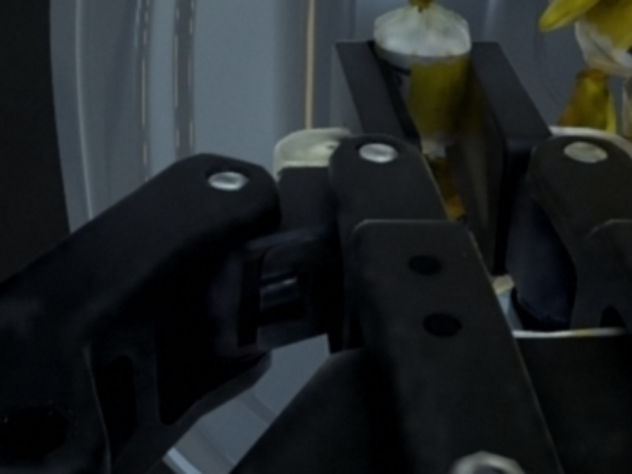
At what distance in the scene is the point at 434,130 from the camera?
0.537 ft

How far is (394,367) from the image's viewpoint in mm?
86

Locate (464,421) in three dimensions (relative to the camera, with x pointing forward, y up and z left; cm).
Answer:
(8.1, -1.4, -1.1)

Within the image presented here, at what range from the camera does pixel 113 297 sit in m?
0.10

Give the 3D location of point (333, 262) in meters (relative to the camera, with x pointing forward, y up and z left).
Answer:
(0.123, -0.003, -0.002)

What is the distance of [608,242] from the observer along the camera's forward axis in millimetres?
106

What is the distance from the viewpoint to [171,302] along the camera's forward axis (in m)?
0.13

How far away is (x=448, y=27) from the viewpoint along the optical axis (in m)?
0.16

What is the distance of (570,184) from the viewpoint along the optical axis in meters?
0.12

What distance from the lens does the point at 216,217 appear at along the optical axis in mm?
111

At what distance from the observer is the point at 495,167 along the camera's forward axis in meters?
0.14
